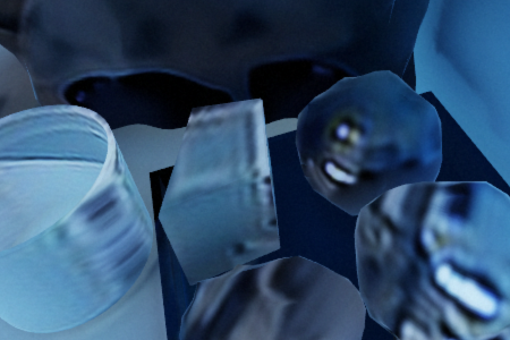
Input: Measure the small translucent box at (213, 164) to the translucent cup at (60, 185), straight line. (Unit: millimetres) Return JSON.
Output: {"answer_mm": 88}
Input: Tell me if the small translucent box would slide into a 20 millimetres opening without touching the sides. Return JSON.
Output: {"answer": false}
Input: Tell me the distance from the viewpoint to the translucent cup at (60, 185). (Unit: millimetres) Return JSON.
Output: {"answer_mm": 186}
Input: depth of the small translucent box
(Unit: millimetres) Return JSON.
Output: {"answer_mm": 130}
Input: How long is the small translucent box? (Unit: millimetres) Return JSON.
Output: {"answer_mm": 55}
